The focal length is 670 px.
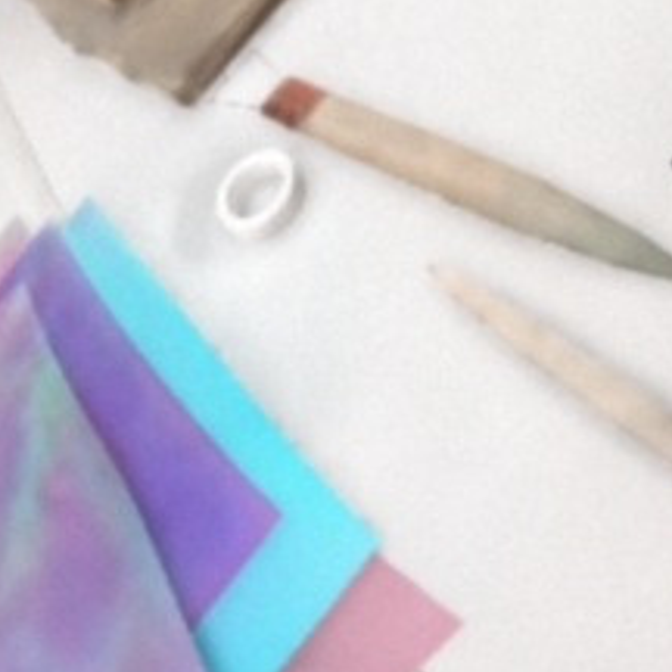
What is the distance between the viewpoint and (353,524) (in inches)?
9.67

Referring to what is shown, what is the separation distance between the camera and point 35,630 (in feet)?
0.961

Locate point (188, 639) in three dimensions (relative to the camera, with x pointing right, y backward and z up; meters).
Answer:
(-0.065, -0.254, -0.123)

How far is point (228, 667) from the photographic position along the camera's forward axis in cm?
24.8

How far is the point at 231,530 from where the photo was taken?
0.877 feet

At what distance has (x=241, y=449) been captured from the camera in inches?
11.07

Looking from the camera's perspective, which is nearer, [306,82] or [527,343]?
[527,343]

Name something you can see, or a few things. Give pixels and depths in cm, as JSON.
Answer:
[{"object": "white tape roll", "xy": [231, 206], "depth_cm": 33.1}]

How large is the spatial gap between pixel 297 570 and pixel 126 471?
3.99 inches

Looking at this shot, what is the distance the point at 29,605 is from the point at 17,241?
241 millimetres

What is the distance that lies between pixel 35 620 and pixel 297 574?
151 millimetres

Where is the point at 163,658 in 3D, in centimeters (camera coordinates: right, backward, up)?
(-7.7, -25.6, -13.4)

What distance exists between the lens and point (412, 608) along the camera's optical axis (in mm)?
226

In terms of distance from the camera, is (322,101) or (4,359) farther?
(4,359)

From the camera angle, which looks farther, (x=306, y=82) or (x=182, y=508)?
(x=306, y=82)

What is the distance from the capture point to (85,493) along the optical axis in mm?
306

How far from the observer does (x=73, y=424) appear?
0.327 meters

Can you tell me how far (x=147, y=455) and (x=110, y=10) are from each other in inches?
14.02
